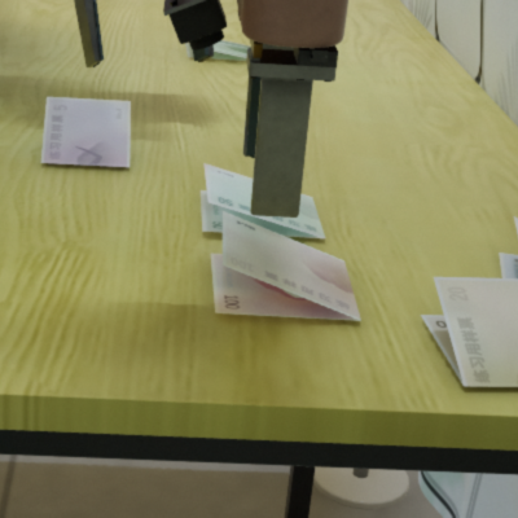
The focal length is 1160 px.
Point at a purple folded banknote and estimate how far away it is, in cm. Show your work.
Pixel: (100, 126)
Edges: (44, 129), (130, 134)
Span in pixels = sqrt((130 - 44)^2 + (134 - 129)^2) = 86 px
Real span ≈ 5.8 cm
Distance from the camera = focal length * real span / span in pixels = 1160 * 5.8 / 86 = 78.2 cm
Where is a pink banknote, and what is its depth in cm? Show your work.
Pixel: (272, 263)
Edges: (211, 261), (346, 269)
Span in pixels = sqrt((346 - 211)^2 + (269 - 261)^2) = 135 px
Real span ≈ 7.5 cm
Distance from the camera = focal length * real span / span in pixels = 1160 * 7.5 / 135 = 64.4 cm
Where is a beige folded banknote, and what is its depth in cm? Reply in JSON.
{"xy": [505, 333], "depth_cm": 55.6}
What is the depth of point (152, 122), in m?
0.87
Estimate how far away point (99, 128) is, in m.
0.79
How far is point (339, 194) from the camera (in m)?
0.76
